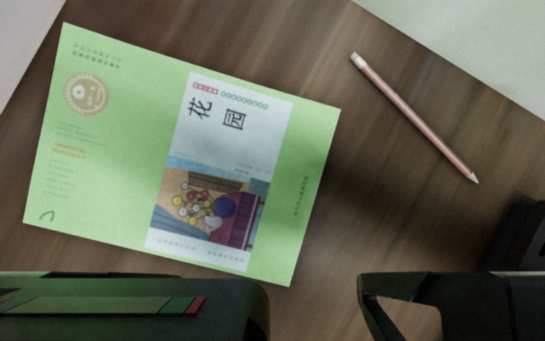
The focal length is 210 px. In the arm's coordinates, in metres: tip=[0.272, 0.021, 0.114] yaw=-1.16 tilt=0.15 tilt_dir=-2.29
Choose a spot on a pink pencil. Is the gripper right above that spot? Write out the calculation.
Pink pencil: at (356, 59)
Going straight down, the gripper lands at: (266, 242)
Offset right in the image ≈ 0.085 m
Offset up in the image ≈ 0.168 m
Image right, in the arm's axes = (cos(yaw), sin(yaw)) = (cos(-1.16), sin(-1.16)) = (0.399, -0.917)
Image up, in the arm's axes = (-sin(yaw), cos(yaw)) = (0.917, 0.399)
Move = offset right * image right + offset up * image up = 0.085 * (0.399, -0.917) + 0.168 * (0.917, 0.399) = (0.188, -0.011) m
Target = tip + move = (0.272, 0.021) + (0.188, -0.011) = (0.460, 0.010) m
Distance to move = sqrt(0.188^2 + (-0.011)^2) = 0.188 m
Lined up (within 0.02 m)? 0.188 >= 0.02, so no
